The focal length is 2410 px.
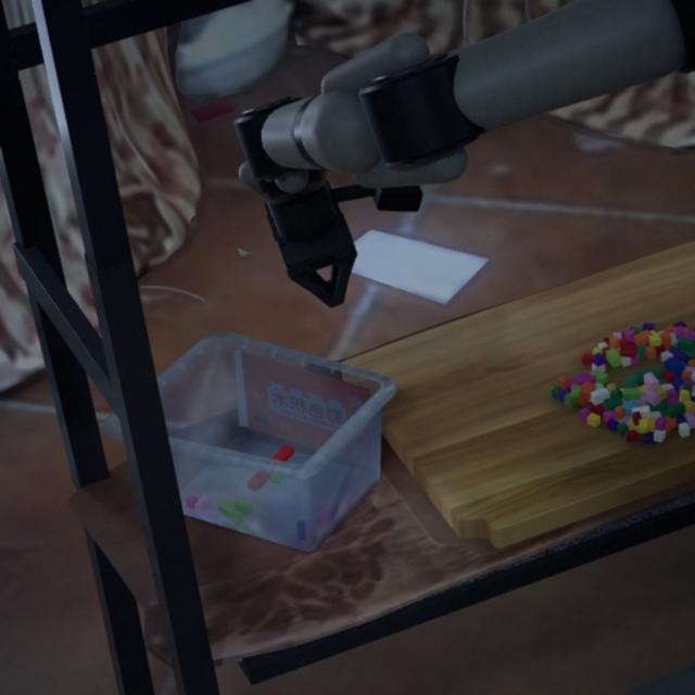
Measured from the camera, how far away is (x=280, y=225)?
221.9 cm

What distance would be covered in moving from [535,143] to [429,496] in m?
1.415

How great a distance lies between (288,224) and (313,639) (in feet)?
1.244

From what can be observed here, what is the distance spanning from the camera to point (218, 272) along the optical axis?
3.401 metres

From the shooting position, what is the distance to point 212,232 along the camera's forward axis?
3485 mm

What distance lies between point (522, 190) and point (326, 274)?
0.335m

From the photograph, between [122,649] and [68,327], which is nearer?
[68,327]

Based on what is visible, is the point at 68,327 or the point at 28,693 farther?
the point at 28,693

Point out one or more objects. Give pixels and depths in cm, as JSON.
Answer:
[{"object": "clear plastic tub", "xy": [336, 426], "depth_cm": 230.2}]

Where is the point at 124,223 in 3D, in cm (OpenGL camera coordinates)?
(-16.8, 9.4, -182.1)

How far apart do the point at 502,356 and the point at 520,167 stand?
118.0cm

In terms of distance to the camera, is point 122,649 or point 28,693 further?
point 28,693

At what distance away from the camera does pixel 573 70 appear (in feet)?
5.877

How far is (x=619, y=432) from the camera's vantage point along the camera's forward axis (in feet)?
7.491

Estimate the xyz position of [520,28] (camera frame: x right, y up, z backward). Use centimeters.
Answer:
(13.0, 23.9, -181.0)

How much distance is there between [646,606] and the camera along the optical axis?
2762mm

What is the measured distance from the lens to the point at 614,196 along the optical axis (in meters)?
3.463

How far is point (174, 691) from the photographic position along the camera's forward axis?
2.723m
